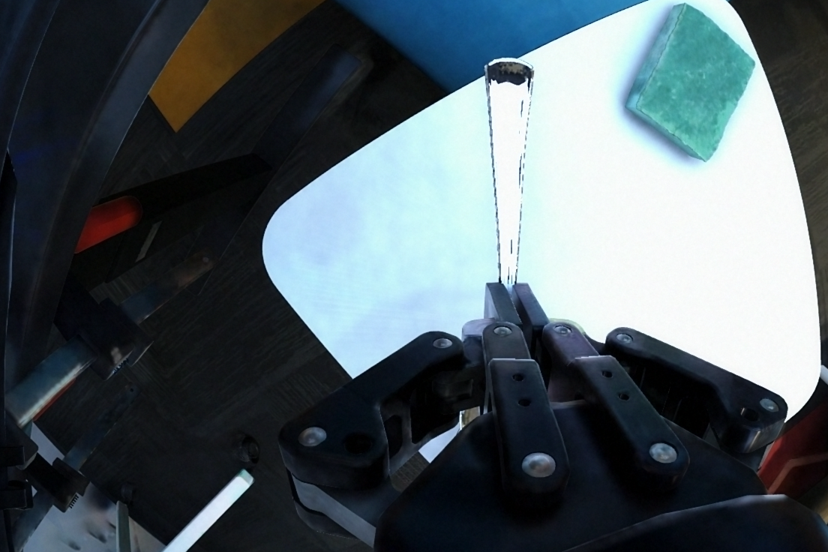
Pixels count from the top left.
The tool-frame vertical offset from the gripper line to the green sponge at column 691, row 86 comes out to 103 millimeters up.
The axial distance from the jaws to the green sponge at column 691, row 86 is 76 millimeters.
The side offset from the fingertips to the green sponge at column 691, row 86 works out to 123 millimeters to the right.
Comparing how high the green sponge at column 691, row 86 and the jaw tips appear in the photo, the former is higher.
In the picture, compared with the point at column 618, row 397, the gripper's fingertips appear higher.
